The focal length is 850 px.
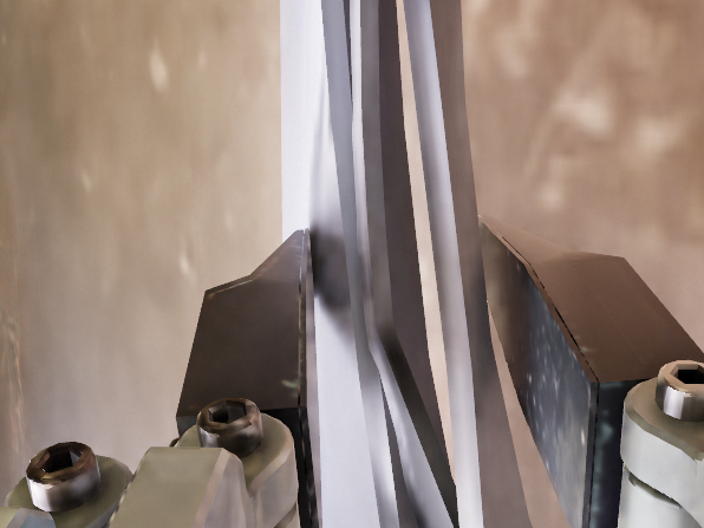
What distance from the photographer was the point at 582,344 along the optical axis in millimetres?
84

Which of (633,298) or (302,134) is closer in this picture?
(633,298)

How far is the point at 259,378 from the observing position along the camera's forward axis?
0.08 meters

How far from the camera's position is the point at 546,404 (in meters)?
0.10

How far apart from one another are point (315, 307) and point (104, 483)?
0.07 m

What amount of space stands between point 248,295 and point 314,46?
4.8cm

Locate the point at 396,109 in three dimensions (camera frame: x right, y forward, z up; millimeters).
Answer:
(6, 117, 21)

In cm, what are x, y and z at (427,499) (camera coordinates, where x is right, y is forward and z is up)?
(1.0, 10.9, -3.0)

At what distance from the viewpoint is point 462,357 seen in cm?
10.0

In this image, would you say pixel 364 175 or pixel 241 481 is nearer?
pixel 241 481

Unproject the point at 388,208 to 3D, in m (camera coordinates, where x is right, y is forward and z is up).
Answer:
(0.005, 0.113, 0.007)

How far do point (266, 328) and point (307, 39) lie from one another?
0.06 meters

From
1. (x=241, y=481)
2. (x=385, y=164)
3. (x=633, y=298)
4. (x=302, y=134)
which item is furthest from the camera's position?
(x=302, y=134)

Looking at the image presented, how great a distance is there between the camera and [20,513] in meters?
0.05

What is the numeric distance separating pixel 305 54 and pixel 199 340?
0.07 m

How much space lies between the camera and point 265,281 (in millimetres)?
102

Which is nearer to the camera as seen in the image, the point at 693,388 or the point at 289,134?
the point at 693,388

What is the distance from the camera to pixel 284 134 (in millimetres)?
155

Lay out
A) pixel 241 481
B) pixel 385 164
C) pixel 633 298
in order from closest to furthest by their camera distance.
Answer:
pixel 241 481
pixel 633 298
pixel 385 164

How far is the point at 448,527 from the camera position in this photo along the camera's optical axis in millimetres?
107

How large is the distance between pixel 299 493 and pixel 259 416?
0.050 ft

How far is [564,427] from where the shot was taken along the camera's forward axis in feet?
0.29

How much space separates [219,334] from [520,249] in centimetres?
4.1
